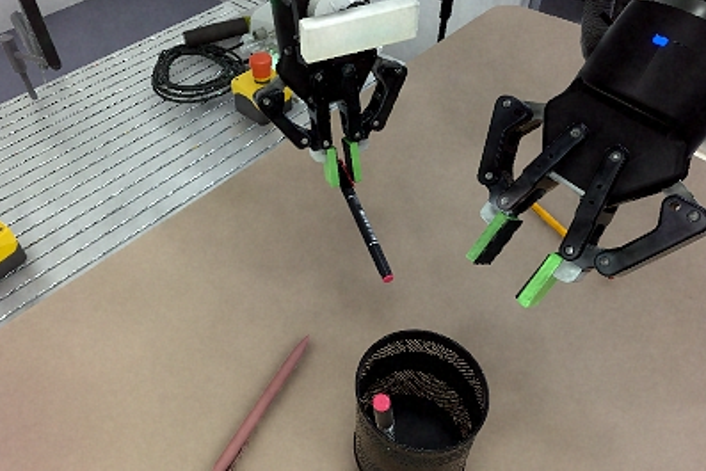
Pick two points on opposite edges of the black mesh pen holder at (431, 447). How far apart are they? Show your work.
Actual span ≈ 8.2 cm
Opposite edges: (355, 399), (489, 399)
Apparent span = 489 - 355 = 134 px
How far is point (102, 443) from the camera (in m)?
0.429
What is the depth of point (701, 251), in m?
0.527
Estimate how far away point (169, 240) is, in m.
0.574
